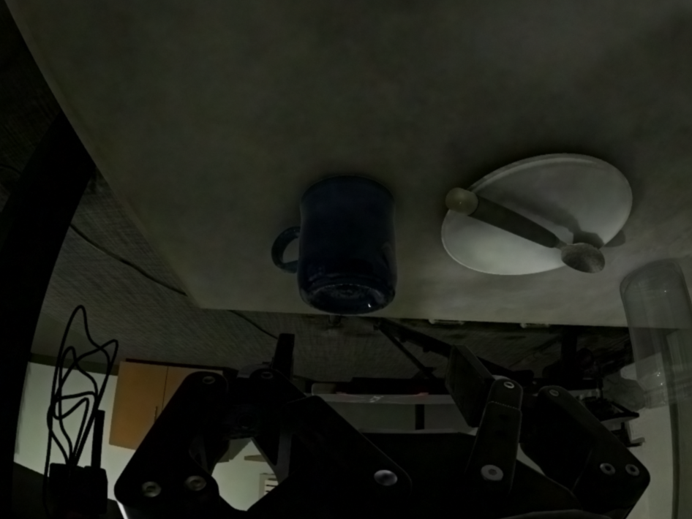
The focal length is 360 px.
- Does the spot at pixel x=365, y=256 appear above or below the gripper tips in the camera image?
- In the camera image, the spot at pixel x=365, y=256 is above the gripper tips.
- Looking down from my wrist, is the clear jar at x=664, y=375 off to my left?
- no
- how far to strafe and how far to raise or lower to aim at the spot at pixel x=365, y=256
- It needs 1 millimeter left and 40 millimeters up.
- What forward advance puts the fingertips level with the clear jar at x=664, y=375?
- The clear jar at x=664, y=375 is 29 millimeters ahead.
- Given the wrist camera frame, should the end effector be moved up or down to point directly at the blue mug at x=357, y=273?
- Move the hand up.
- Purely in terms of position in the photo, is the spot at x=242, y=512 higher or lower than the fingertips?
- In the photo, the spot at x=242, y=512 appears lower than the fingertips.
